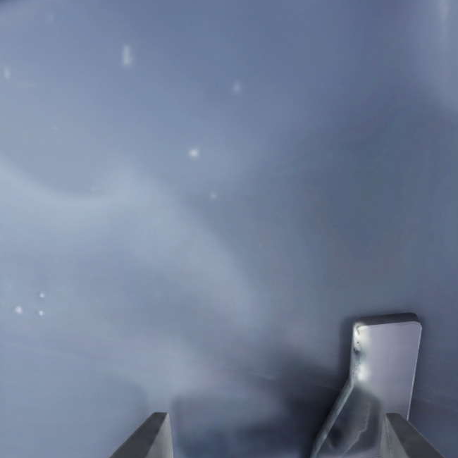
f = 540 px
Camera view: pixel 221,304 left or right of the gripper? -> I'm going with left.
left or right of the gripper, pixel 452,134? -> Confirmed: right.
From the gripper's perspective, how far above or below its aim is pixel 452,134? -> That's 59 mm up, gripper frame.
